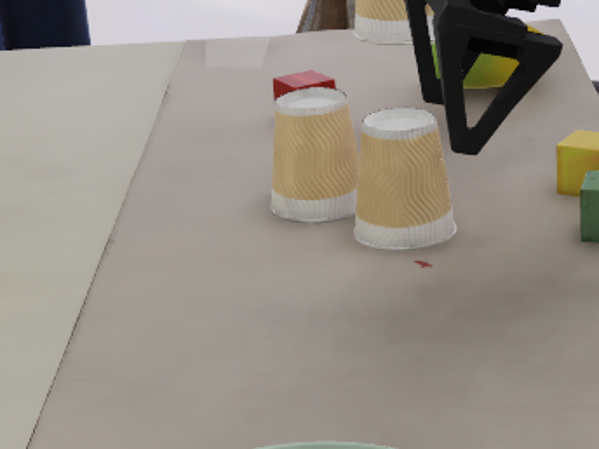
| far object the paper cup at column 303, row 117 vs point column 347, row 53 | point column 347, row 53 |
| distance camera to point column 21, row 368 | 0.927 m |
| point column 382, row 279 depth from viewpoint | 1.006 m |
